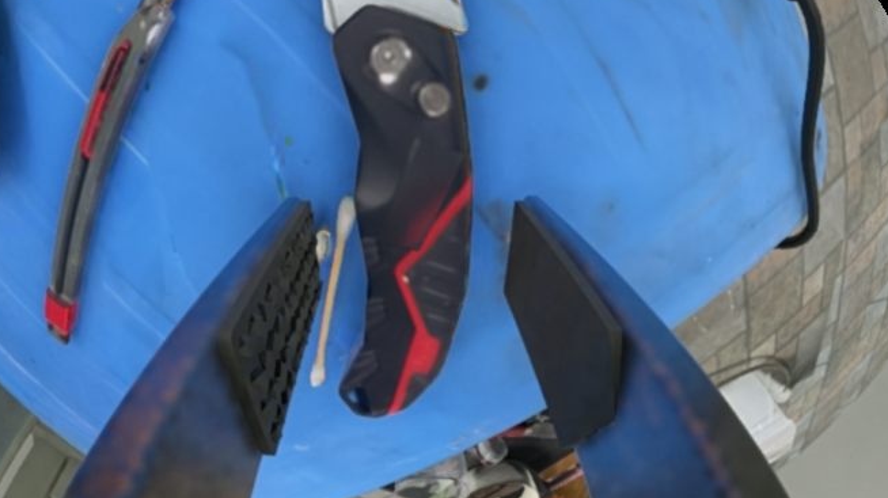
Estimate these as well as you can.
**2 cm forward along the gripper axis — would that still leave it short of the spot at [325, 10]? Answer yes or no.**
no

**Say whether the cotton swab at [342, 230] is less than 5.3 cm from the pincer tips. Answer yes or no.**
yes

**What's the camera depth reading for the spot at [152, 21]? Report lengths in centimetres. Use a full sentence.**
From the viewpoint of this photo, the spot at [152, 21] is 6.6 cm away.

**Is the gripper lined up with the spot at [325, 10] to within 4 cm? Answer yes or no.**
no

